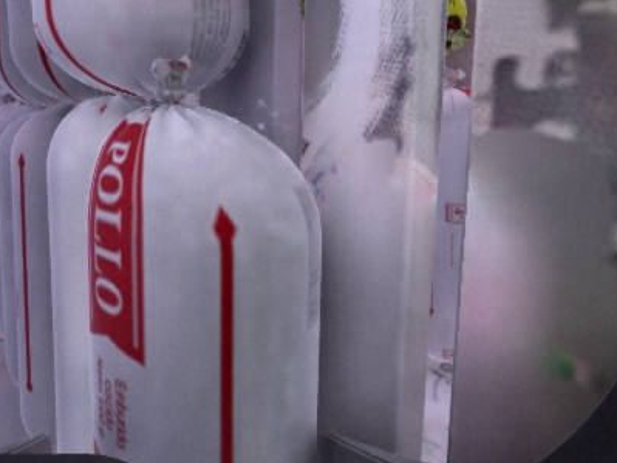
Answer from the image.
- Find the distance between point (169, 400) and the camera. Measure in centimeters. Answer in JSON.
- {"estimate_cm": 12.4}
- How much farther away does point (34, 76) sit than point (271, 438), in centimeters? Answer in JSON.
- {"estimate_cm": 6.1}
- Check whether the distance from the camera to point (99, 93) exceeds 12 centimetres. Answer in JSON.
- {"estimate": true}
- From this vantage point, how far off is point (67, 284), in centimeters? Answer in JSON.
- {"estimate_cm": 18.1}
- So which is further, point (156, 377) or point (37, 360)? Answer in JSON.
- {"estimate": "point (37, 360)"}
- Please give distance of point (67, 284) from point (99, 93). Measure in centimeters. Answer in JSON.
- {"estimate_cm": 8.2}
